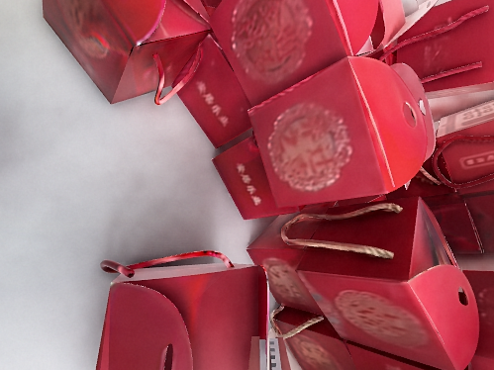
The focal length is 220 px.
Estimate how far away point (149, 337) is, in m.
0.119
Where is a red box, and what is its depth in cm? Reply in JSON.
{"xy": [133, 46], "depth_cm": 15.3}
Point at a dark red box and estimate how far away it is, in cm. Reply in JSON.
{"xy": [412, 286], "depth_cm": 13.6}
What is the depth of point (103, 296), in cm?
18.4
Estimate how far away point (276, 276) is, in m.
0.267
